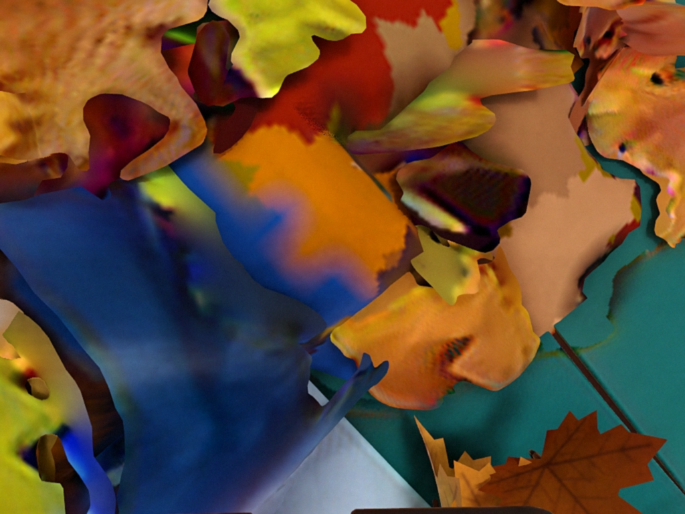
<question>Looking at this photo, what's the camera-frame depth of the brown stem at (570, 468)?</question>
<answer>About 16.5 centimeters</answer>
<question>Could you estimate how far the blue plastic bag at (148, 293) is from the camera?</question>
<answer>About 13.4 centimeters</answer>
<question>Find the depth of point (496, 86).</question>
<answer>About 17.4 centimeters</answer>
